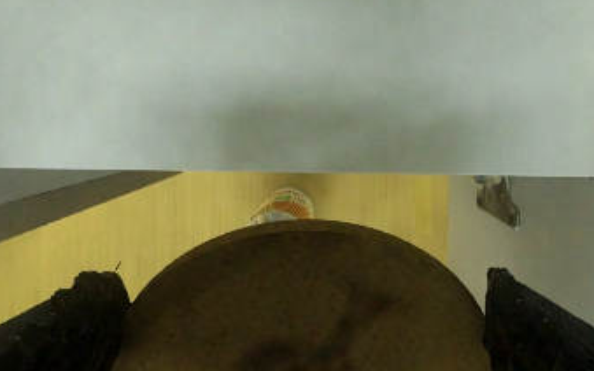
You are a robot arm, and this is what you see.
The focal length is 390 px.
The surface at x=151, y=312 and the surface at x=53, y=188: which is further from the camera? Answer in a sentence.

The surface at x=53, y=188 is more distant.

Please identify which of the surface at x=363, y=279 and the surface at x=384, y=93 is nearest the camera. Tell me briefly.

The surface at x=363, y=279, it seems.

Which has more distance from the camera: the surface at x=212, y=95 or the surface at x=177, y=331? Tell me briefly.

The surface at x=212, y=95.

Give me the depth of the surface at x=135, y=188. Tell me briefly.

About 0.279 m from the camera.

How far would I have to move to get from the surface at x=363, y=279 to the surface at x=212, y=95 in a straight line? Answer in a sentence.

It comes to 0.095 m.

